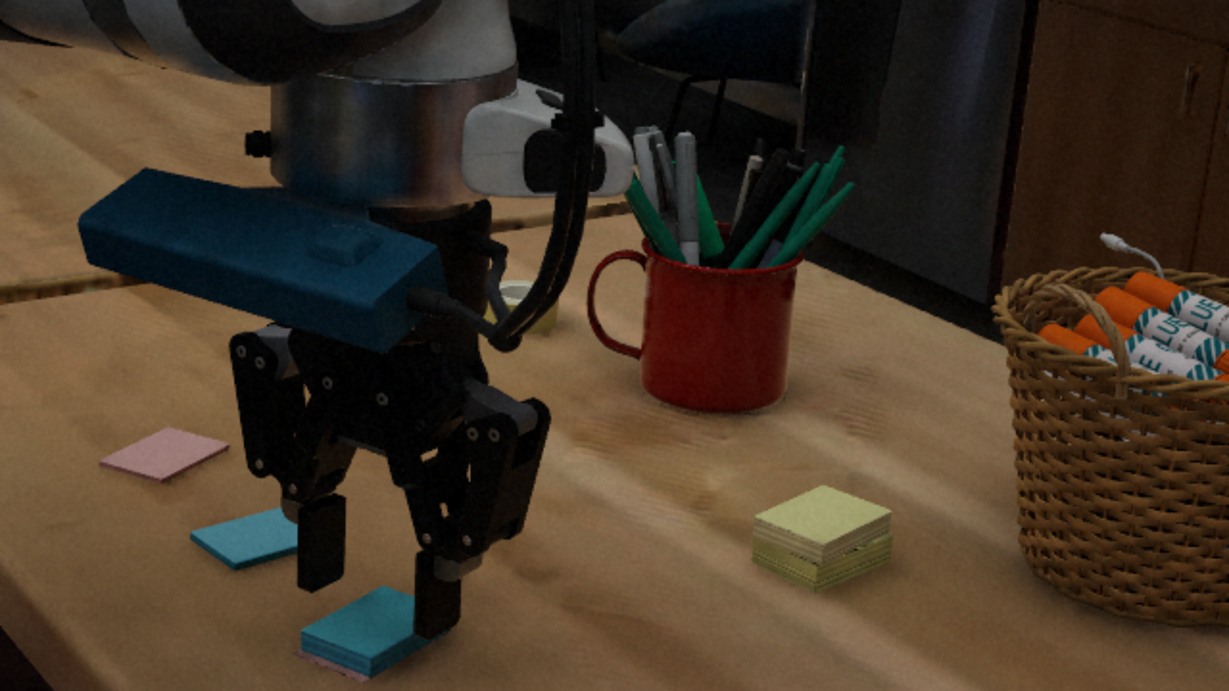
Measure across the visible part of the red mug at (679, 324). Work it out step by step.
Real span ≈ 11.1 cm
Endpoints: (587, 317), (790, 334)
Span in the image = √((790 − 587)² + (334 − 317)²) = 204 px
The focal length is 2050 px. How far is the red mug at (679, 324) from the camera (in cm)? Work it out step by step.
Distance from the camera = focal length × real span / span in the image = 2050 × 11.1 / 204 = 111.5 cm
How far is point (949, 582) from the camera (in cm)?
90.1
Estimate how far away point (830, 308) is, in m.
1.249
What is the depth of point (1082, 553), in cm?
87.6
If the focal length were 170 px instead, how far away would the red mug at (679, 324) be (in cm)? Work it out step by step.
Distance from the camera = focal length × real span / span in the image = 170 × 11.1 / 204 = 9.2 cm
